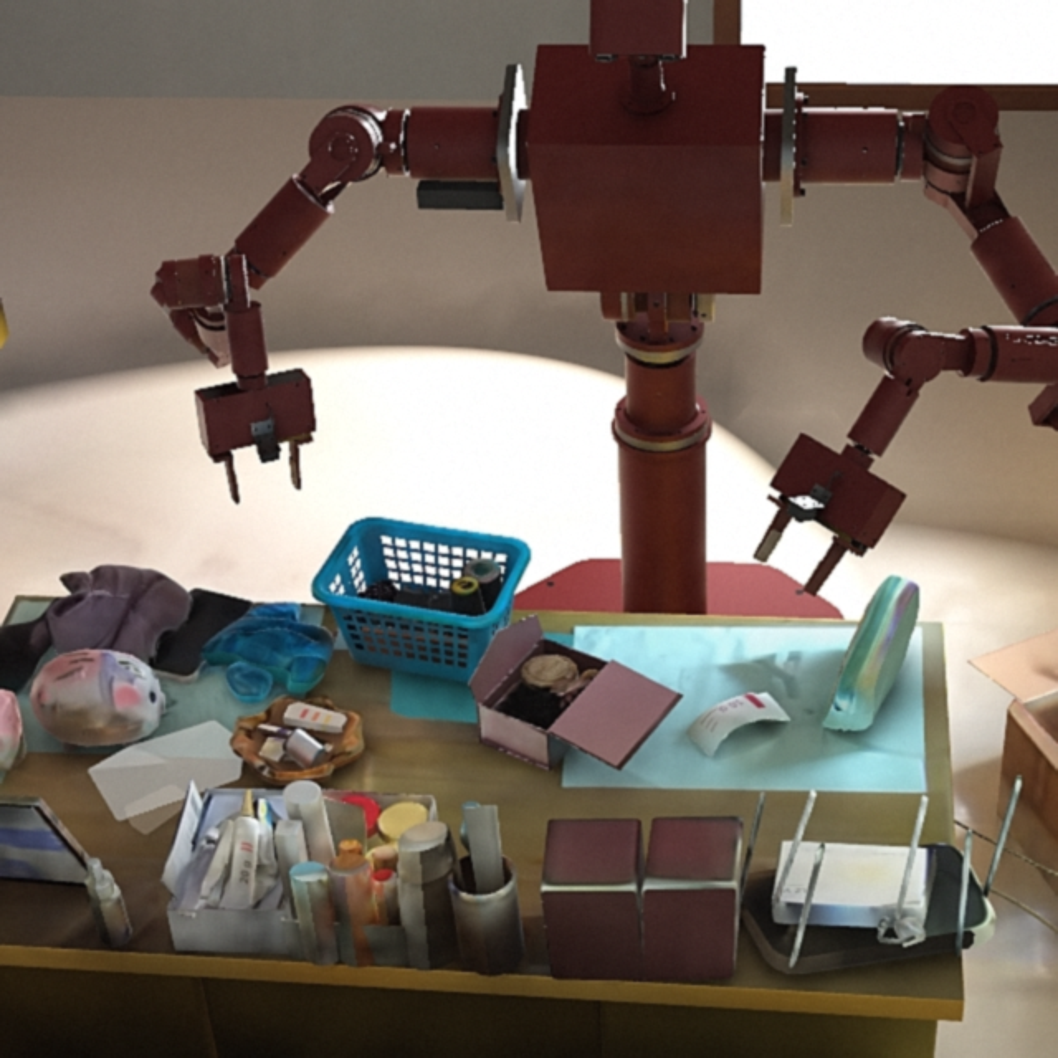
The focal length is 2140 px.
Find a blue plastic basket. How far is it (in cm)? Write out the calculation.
Pixel: (480, 642)
Opposite edges: (312, 578), (510, 613)
Apparent size = sqrt((510 - 312)^2 + (613 - 578)^2) = 201 px
True size: about 24.5 cm
Distance from the camera = focal length * true size / apparent size = 2140 * 24.5 / 201 = 260.8 cm
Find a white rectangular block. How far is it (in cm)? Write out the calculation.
Pixel: (326, 723)
Opposite edges: (285, 712), (345, 722)
Apparent size = sqrt((345 - 285)^2 + (722 - 712)^2) = 61 px
True size: about 7.6 cm
Distance from the camera = focal length * true size / apparent size = 2140 * 7.6 / 61 = 266.6 cm
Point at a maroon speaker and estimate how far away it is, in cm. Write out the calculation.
Pixel: (675, 883)
Opposite edges: (687, 979), (694, 816)
Apparent size = sqrt((694 - 687)^2 + (979 - 816)^2) = 163 px
True size: about 17.3 cm
Distance from the camera = focal length * true size / apparent size = 2140 * 17.3 / 163 = 227.1 cm
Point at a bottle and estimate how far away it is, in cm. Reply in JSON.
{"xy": [344, 885], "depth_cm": 220.5}
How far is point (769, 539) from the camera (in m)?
2.49
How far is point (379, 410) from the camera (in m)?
4.46
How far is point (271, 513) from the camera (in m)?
4.18
